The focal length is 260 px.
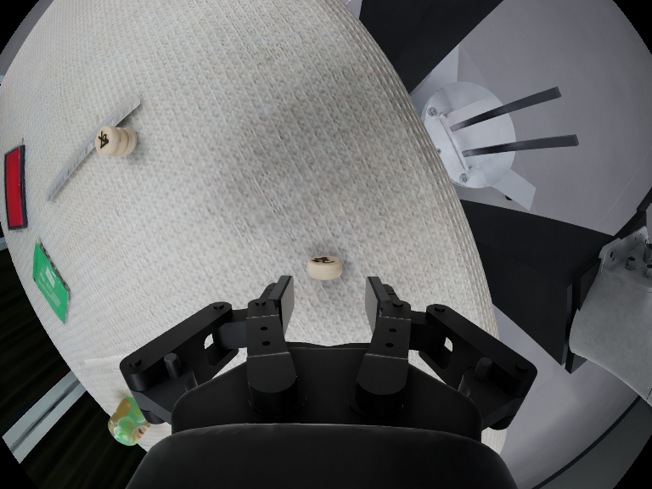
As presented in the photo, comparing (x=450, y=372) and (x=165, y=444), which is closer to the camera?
(x=165, y=444)

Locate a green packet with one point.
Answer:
[49,283]

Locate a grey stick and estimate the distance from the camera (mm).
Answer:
[59, 178], 169 mm

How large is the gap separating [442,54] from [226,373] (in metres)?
0.600

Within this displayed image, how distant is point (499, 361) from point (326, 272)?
0.122m

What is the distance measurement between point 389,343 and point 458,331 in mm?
32

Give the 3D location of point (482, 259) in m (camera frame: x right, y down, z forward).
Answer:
(0.294, 0.028, 0.427)

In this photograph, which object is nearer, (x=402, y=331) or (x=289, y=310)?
(x=402, y=331)

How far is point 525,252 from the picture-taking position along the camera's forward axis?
0.310 meters

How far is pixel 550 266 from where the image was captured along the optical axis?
24.9 centimetres

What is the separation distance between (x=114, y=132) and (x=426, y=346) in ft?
0.831

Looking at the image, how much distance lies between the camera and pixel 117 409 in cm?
22.6

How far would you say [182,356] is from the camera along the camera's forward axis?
0.250 feet

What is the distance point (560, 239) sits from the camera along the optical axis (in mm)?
279

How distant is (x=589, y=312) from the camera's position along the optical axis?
0.590 feet

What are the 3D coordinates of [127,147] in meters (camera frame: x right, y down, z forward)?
(-0.169, -0.083, 0.166)

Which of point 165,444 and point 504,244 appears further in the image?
point 504,244

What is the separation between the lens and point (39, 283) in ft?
0.694

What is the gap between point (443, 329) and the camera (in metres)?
0.092
